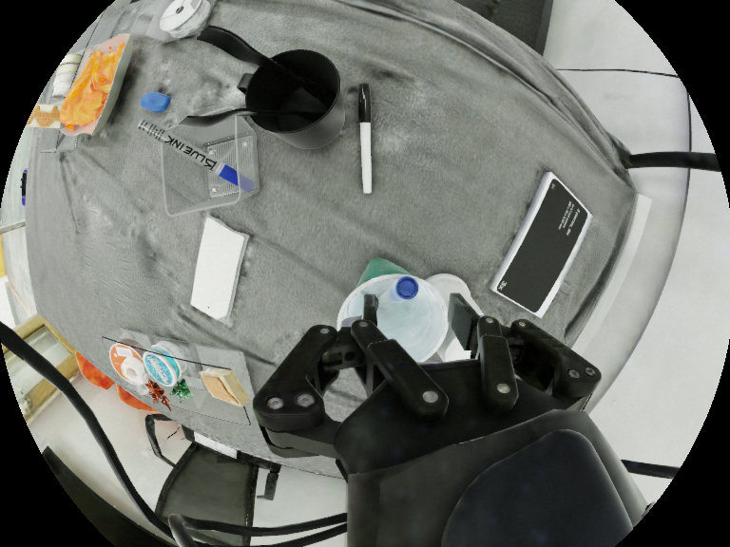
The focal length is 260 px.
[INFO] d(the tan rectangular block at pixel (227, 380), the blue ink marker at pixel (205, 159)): 27.5 centimeters
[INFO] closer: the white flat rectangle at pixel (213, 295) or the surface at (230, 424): the white flat rectangle at pixel (213, 295)
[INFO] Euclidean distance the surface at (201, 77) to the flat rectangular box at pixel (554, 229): 55.0 centimeters
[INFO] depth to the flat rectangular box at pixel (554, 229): 29.5 centimeters
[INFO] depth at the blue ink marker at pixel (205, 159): 22.2 centimeters
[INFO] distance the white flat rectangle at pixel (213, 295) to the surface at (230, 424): 32.3 centimeters
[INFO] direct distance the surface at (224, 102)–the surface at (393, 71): 22.0 centimeters
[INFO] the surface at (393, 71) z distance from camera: 24.4 centimeters
